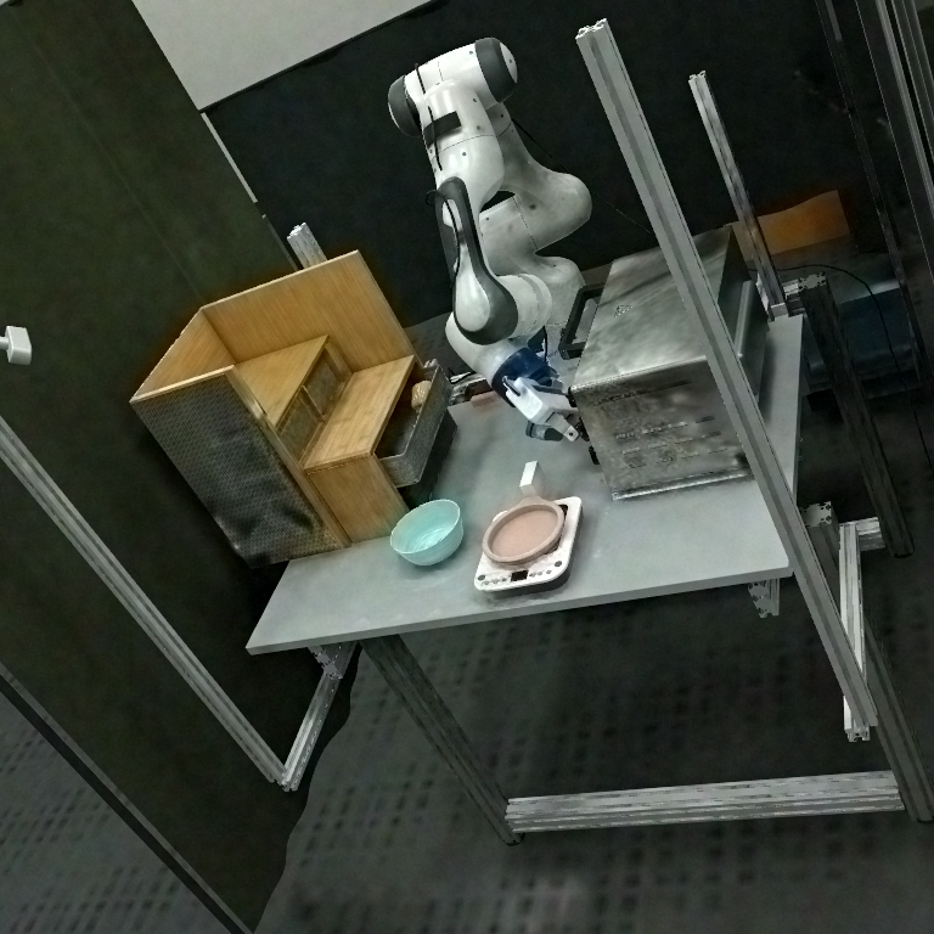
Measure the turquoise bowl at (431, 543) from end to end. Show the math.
Real size ≈ 11.8 cm
Edges: (395, 550), (460, 518)
Size in the image = sqrt((460 - 395)^2 + (550 - 518)^2) = 72 px
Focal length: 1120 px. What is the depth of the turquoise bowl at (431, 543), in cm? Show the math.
Depth = focal length * real size / size in the image = 1120 * 11.8 / 72 = 183.6 cm
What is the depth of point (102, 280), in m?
2.035
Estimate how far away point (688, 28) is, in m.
2.491
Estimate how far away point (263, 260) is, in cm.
246.9
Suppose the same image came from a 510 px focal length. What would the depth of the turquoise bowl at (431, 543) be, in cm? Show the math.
Depth = focal length * real size / size in the image = 510 * 11.8 / 72 = 83.6 cm
